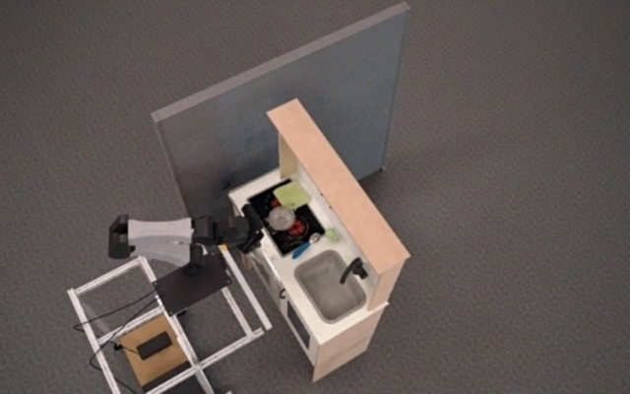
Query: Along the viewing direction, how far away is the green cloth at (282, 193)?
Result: That's 2.28 m.
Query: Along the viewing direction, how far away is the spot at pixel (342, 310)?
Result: That's 2.15 m.
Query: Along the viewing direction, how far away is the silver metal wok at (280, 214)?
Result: That's 2.24 m.
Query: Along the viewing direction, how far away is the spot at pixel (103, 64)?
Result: That's 3.39 m.
